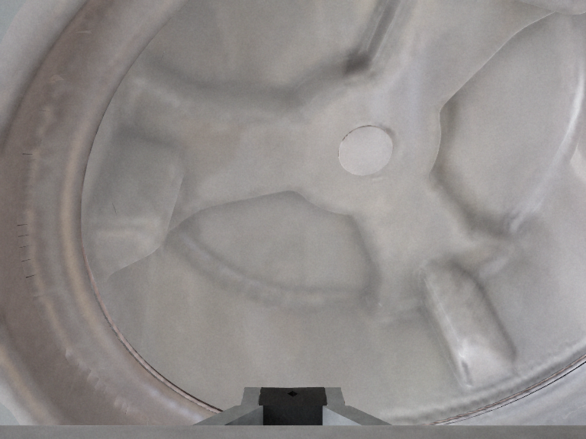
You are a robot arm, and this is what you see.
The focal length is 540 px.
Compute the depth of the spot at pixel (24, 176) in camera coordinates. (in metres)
Approximately 0.150 metres.

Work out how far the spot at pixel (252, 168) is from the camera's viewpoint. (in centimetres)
I'd say 25.1 centimetres.

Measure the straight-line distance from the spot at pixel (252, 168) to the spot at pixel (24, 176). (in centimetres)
About 11.6 centimetres.

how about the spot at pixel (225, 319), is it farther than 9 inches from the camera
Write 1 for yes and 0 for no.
1

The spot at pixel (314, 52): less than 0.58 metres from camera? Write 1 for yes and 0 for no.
1

